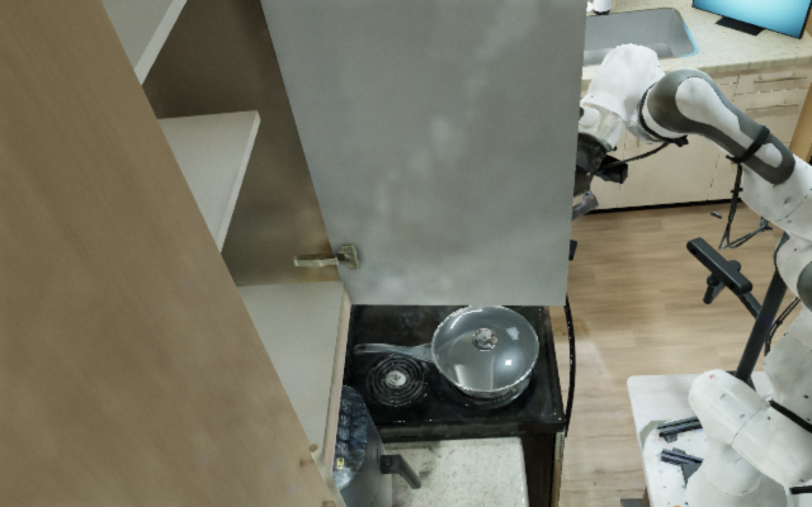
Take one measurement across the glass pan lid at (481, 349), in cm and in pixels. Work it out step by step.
True size ≈ 27.1 cm
Edges: (431, 349), (539, 349)
Size in the image = 539 − 431 = 108 px
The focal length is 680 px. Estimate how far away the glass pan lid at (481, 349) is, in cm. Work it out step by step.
Depth = focal length × true size / size in the image = 680 × 27.1 / 108 = 170.6 cm
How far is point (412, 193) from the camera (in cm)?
106.1
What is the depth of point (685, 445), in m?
1.679
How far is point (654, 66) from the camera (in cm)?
113.5
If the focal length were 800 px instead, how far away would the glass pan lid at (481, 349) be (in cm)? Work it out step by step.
Depth = focal length × true size / size in the image = 800 × 27.1 / 108 = 200.7 cm
